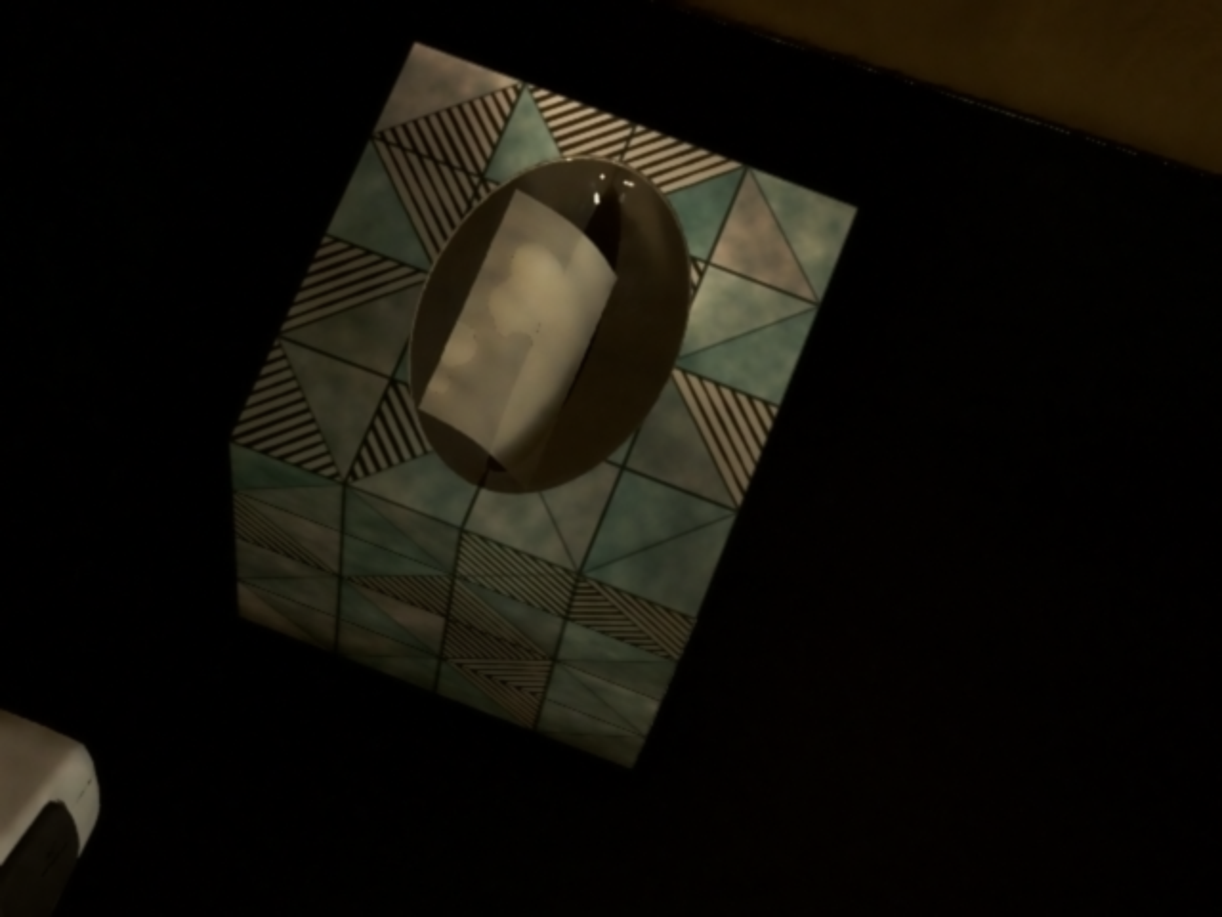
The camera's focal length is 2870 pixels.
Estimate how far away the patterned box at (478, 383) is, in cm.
64.5
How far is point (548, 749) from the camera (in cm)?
74.7
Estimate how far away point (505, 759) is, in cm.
74.5
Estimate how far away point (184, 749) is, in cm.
73.7
